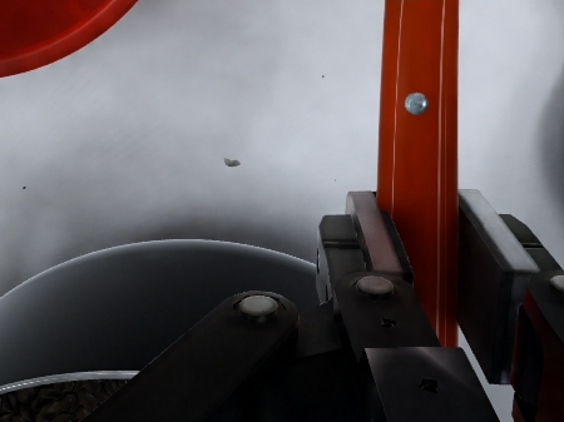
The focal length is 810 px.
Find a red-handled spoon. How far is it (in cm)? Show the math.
Pixel: (405, 163)
Edges: (379, 83), (458, 83)
Apparent size = 458 - 379 = 79 px
Real size: about 1.4 cm
Depth = focal length * real size / apparent size = 810 * 1.4 / 79 = 14.4 cm
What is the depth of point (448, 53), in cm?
14.3
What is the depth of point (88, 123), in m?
0.319
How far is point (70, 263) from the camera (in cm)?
30.5
